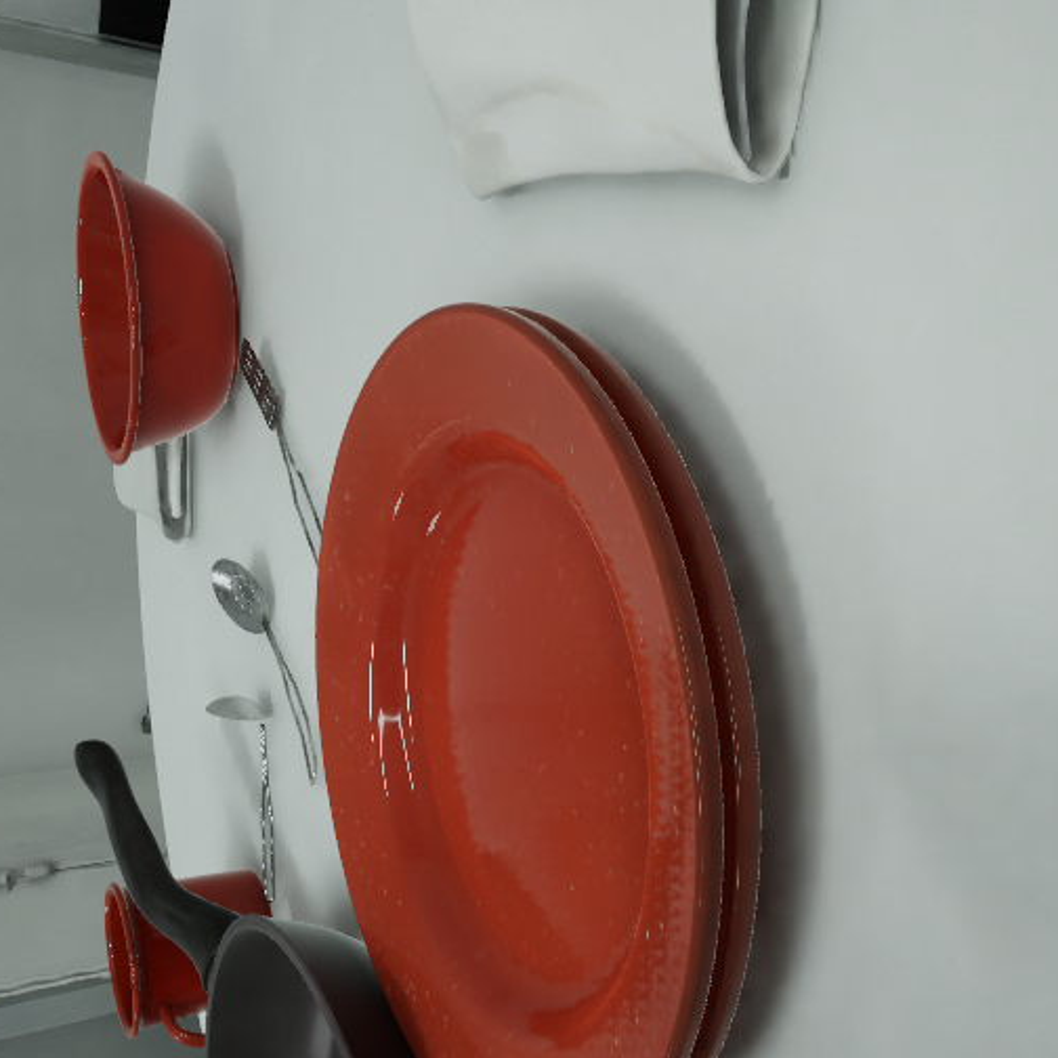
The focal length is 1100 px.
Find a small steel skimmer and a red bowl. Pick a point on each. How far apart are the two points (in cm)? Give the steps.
Small steel skimmer: pixel (225, 567), depth ~ 61.0 cm
Red bowl: pixel (189, 357), depth ~ 58.5 cm
Offset across the image ~ 10.9 cm
Depth offset = 61.0 - 58.5 = 2.5 cm
Total distance = sqrt(offset across the image**2 + depth offset**2) = sqrt(10.9**2 + 2.5**2) = 11.2 cm
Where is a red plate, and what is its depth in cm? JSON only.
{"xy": [569, 746], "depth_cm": 32.1}
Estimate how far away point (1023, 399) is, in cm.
20.2
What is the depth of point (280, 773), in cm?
62.5
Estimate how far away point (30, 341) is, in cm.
109.7
